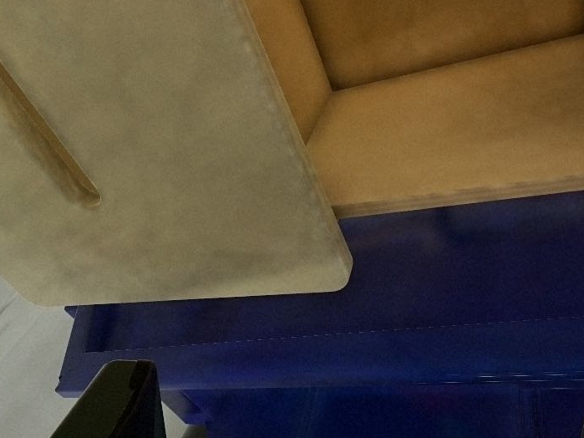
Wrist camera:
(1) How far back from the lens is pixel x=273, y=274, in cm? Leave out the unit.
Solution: 15.6
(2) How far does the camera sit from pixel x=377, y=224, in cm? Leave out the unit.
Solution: 20.8
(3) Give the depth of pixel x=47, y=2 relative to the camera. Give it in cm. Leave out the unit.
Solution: 11.5
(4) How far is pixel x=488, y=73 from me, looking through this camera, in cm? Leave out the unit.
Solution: 17.6
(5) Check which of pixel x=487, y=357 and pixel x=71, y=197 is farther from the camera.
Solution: pixel x=71, y=197
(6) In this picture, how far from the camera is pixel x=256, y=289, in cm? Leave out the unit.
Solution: 16.4
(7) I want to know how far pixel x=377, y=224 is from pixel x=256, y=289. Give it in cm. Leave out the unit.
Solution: 7.0
